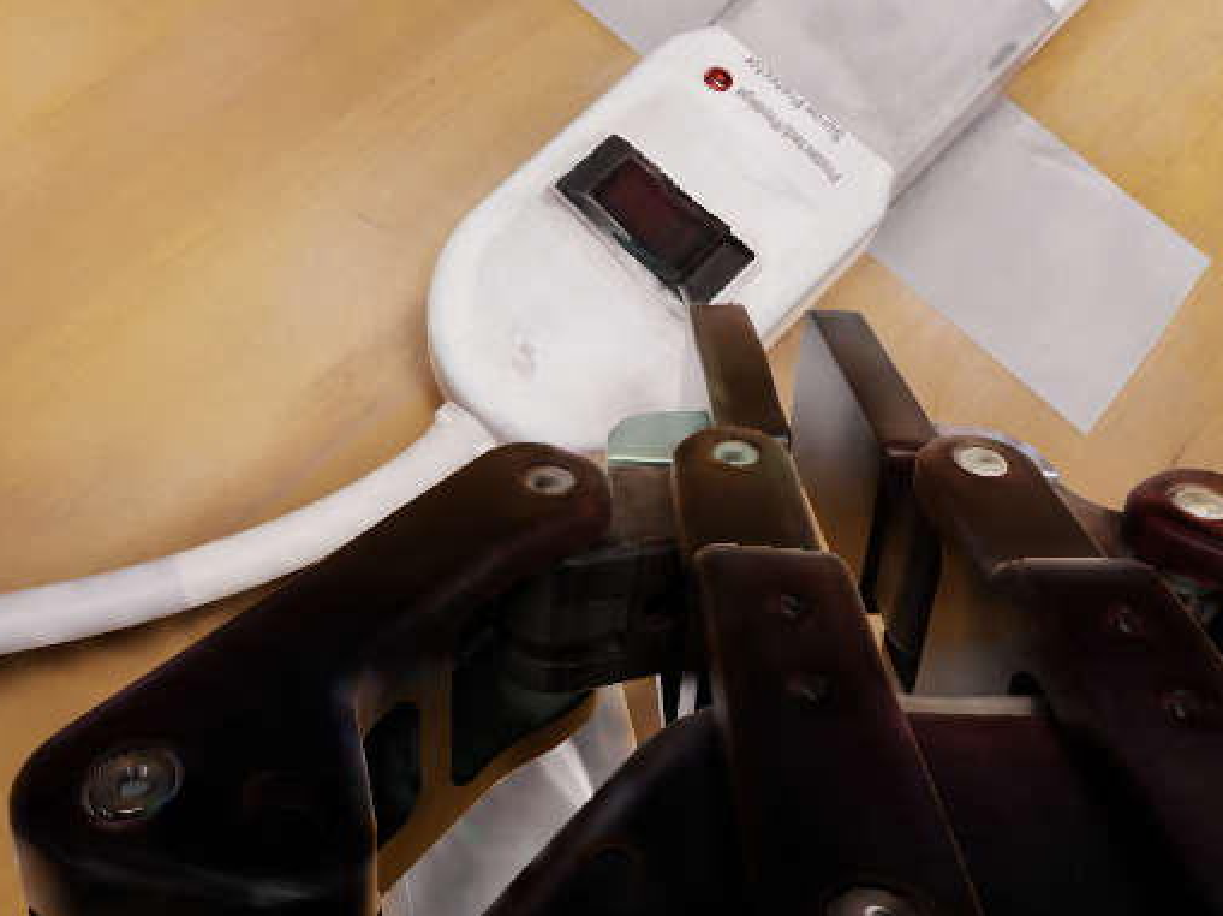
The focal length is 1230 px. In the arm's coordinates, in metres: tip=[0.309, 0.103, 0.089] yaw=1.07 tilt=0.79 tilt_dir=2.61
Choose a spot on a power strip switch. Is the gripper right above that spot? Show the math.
Power strip switch: at (688, 234)
Spot straight below the gripper: (689, 478)
Offset right in the picture ≈ -0.006 m
Offset up in the picture ≈ 0.031 m
Picture right, in the arm's axes = (cos(yaw), sin(yaw)) = (cos(1.07), sin(1.07)) = (0.480, 0.877)
Picture up, in the arm's axes = (-sin(yaw), cos(yaw)) = (-0.877, 0.480)
Move = offset right × picture right + offset up × picture up = -0.006 × (0.480, 0.877) + 0.031 × (-0.877, 0.480) = (-0.030, 0.010) m
Goal = tip + move = (0.309, 0.103) + (-0.030, 0.010) = (0.279, 0.113) m
Distance to move = √((-0.030)² + 0.010²) = 0.032 m
Lined up (within 0.02 m)? 0.032 ≥ 0.02, so no
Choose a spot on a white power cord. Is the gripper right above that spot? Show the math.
White power cord: at (315, 522)
Spot straight below the gripper: (689, 478)
Offset right in the picture ≈ -0.064 m
Offset up in the picture ≈ -0.012 m
Picture right, in the arm's axes = (cos(yaw), sin(yaw)) = (cos(1.07), sin(1.07)) = (0.480, 0.877)
Picture up, in the arm's axes = (-sin(yaw), cos(yaw)) = (-0.877, 0.480)
Move = offset right × picture right + offset up × picture up = -0.064 × (0.480, 0.877) + (-0.012) × (-0.877, 0.480) = (-0.020, -0.062) m
Goal = tip + move = (0.309, 0.103) + (-0.020, -0.062) = (0.289, 0.041) m
Distance to move = √((-0.020)² + (-0.062)²) = 0.065 m
Lined up (within 0.02 m)? 0.065 ≥ 0.02, so no
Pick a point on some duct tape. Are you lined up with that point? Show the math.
Duct tape: at (979, 205)
Spot straight below the gripper: (689, 478)
Offset right in the picture ≈ 0.059 m
Offset up in the picture ≈ 0.057 m
Picture right, in the arm's axes = (cos(yaw), sin(yaw)) = (cos(1.07), sin(1.07)) = (0.480, 0.877)
Picture up, in the arm's axes = (-sin(yaw), cos(yaw)) = (-0.877, 0.480)
Move = offset right × picture right + offset up × picture up = 0.059 × (0.480, 0.877) + 0.057 × (-0.877, 0.480) = (-0.022, 0.079) m
Goal = tip + move = (0.309, 0.103) + (-0.022, 0.079) = (0.287, 0.182) m
Distance to move = √((-0.022)² + 0.079²) = 0.082 m
Lined up (within 0.02 m)? 0.082 ≥ 0.02, so no
